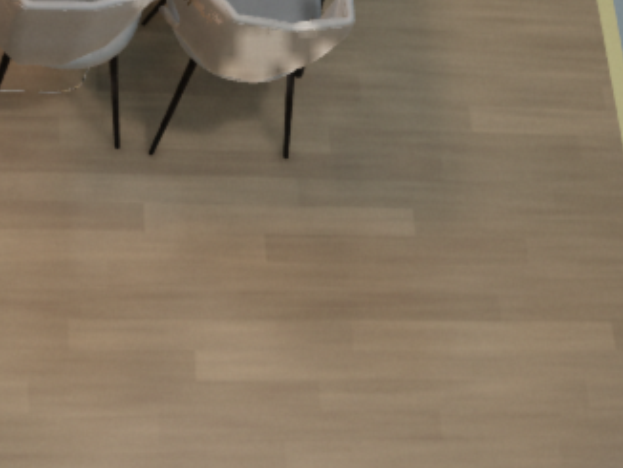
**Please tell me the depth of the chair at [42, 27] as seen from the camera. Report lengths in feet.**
14

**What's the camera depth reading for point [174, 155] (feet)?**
17

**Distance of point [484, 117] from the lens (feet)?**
18

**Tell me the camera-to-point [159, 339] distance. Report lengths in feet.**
16

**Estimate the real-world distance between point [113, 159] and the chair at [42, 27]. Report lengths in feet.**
3

